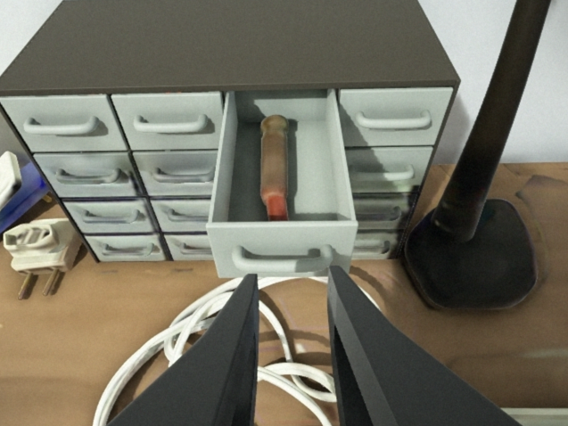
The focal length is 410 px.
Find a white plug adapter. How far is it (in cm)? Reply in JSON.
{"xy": [45, 252], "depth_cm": 28.2}
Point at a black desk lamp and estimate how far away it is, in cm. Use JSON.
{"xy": [497, 255], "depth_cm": 28.0}
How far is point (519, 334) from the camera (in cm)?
26.0
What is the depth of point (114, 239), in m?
0.282
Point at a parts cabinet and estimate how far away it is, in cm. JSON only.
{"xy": [376, 160], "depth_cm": 22.4}
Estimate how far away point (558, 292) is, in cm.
27.8
